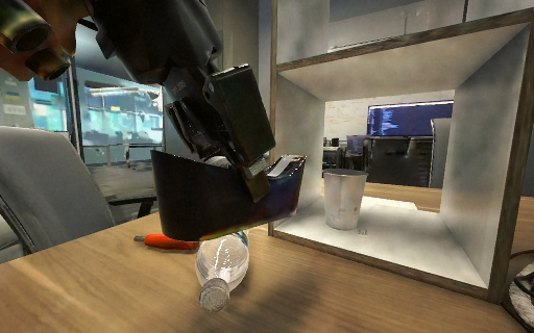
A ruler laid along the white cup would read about 131 mm.
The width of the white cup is 67 mm.
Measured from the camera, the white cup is 358 mm away.
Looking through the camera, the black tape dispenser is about 151 mm away.
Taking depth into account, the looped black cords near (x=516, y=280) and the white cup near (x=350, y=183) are 211 mm apart.
